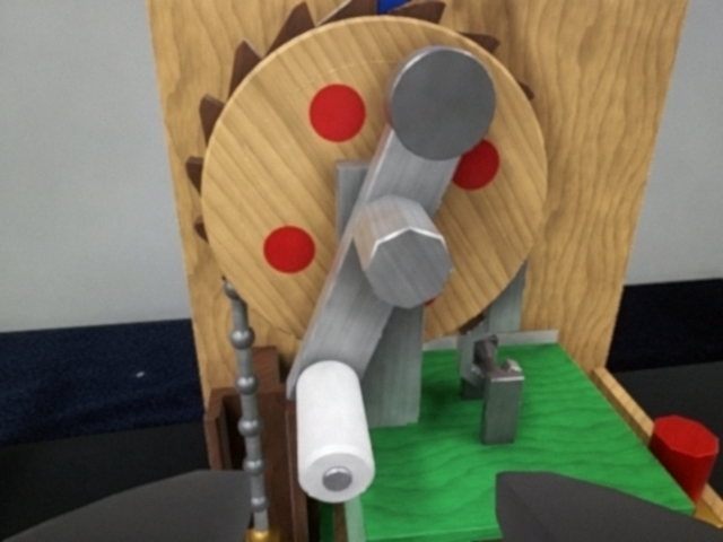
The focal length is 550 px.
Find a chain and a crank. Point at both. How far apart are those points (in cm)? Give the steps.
Chain: at (244, 343), depth ~ 15.4 cm
Crank: at (425, 154), depth ~ 11.4 cm
Gap across the image ~ 6.4 cm
Depth gap = 15.4 - 11.4 = 4.0 cm
Distance = sqrt(gap across the image**2 + depth gap**2) = sqrt(6.4**2 + 4.0**2) = 7.5 cm
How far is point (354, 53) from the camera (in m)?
0.120
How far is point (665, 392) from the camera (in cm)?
44.2
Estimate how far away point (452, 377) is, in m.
0.201
